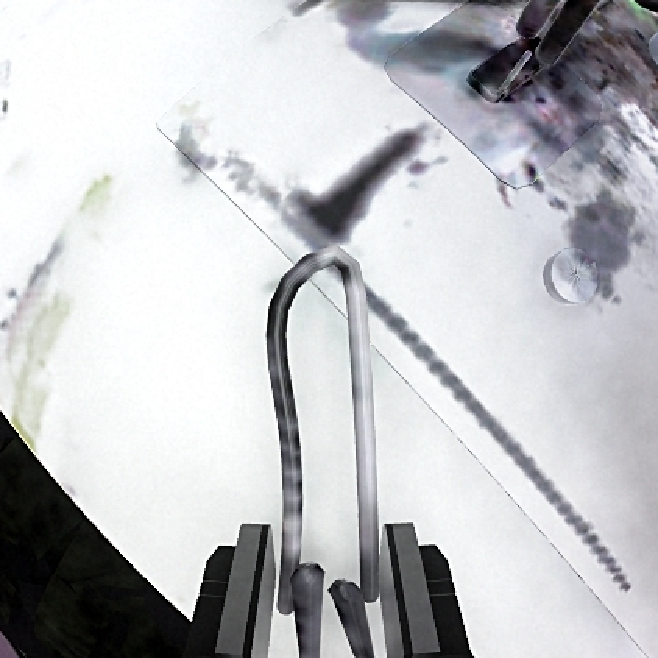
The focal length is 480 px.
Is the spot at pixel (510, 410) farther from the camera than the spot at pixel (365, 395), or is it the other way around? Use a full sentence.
Of the spot at pixel (510, 410) and the spot at pixel (365, 395), the more remote from the camera is the spot at pixel (510, 410).
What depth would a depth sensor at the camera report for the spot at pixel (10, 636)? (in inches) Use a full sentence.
The camera is separated from the spot at pixel (10, 636) by 20.1 in.
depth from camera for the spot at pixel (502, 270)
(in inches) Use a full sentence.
The spot at pixel (502, 270) appears at a camera distance of 6.2 in.
